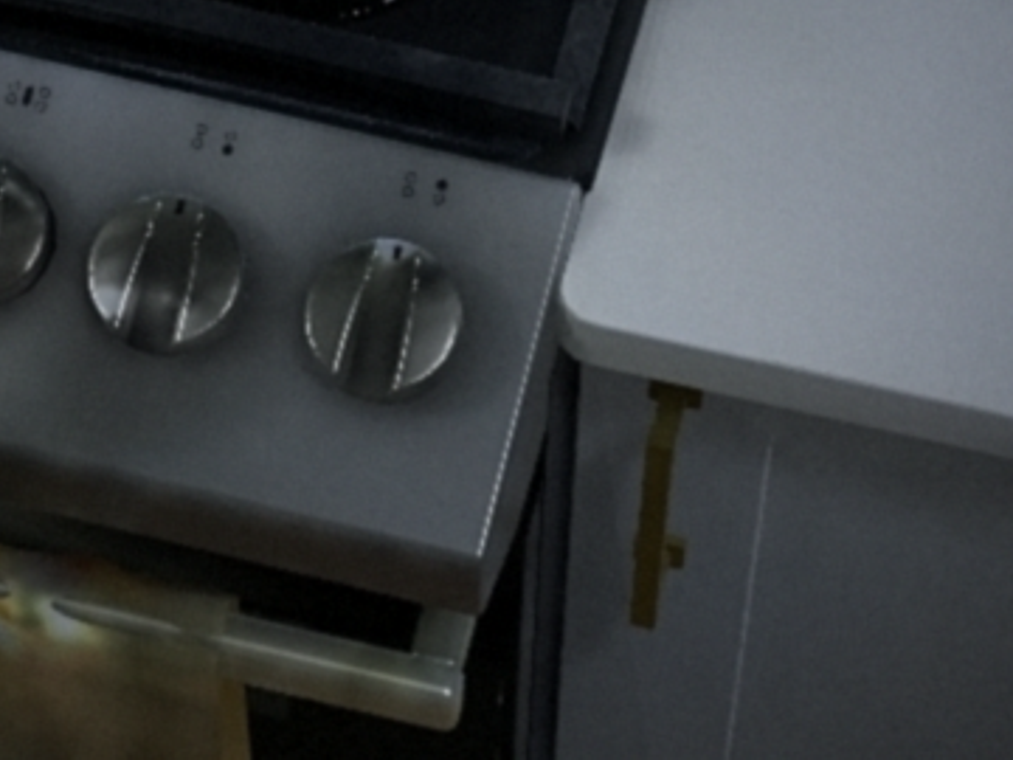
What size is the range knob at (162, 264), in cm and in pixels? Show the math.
Real span ≈ 5.5 cm
Edges: (131, 202), (204, 348)
Span in pixels = √((204 - 131)² + (348 - 202)²) = 163 px
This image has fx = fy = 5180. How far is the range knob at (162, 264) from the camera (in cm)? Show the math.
Depth = focal length × real span / span in pixels = 5180 × 5.5 / 163 = 174.8 cm
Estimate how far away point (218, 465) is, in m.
1.724
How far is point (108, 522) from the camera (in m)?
1.760
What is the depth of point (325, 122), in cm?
176.0
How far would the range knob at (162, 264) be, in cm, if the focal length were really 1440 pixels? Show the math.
Depth = focal length × real span / span in pixels = 1440 × 5.5 / 163 = 48.6 cm
